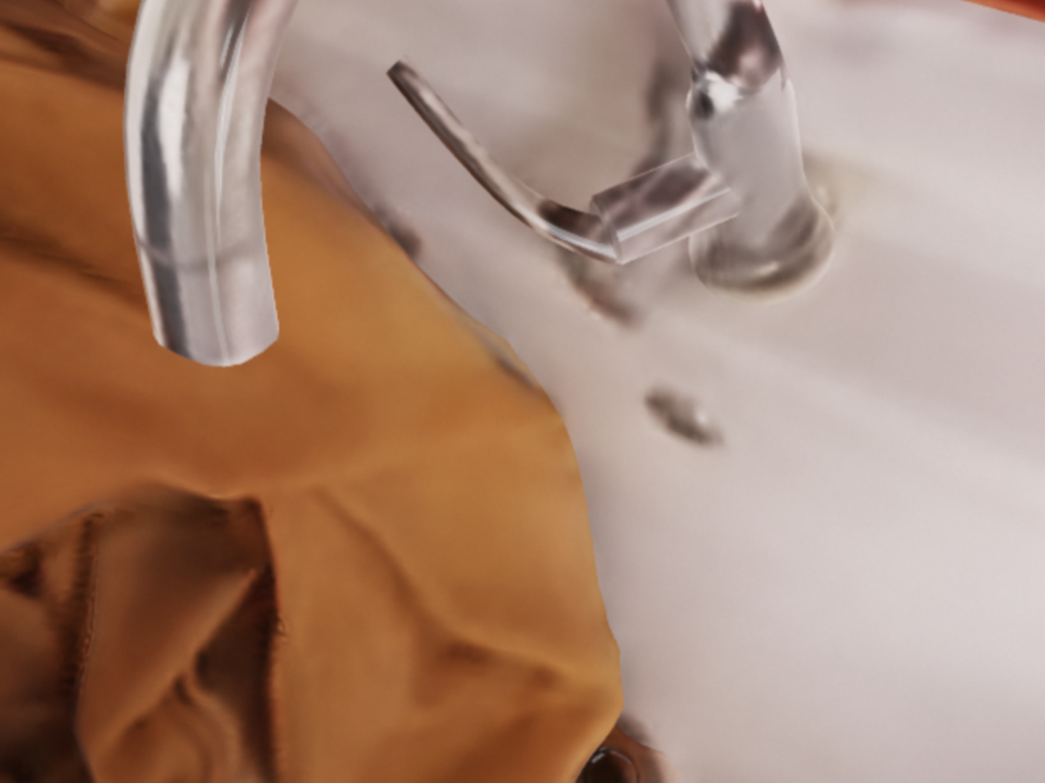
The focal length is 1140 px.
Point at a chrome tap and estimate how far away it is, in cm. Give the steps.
Pixel: (741, 200)
Edge pixels: (603, 223), (802, 165)
Size in the image = √((802 - 603)² + (223 - 165)²) = 207 px
Physical size ≈ 6.2 cm
Distance from the camera = focal length × physical size / size in the image = 1140 × 6.2 / 207 = 34.1 cm
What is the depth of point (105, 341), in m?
0.304
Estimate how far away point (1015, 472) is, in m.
0.322
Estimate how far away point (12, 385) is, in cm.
29.1
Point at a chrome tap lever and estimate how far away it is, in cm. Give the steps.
Pixel: (558, 217)
Edge pixels: (386, 73), (612, 263)
Size in the image = √((612 - 386)² + (263 - 73)²) = 295 px
Physical size ≈ 8.4 cm
Distance from the camera = focal length × physical size / size in the image = 1140 × 8.4 / 295 = 32.5 cm
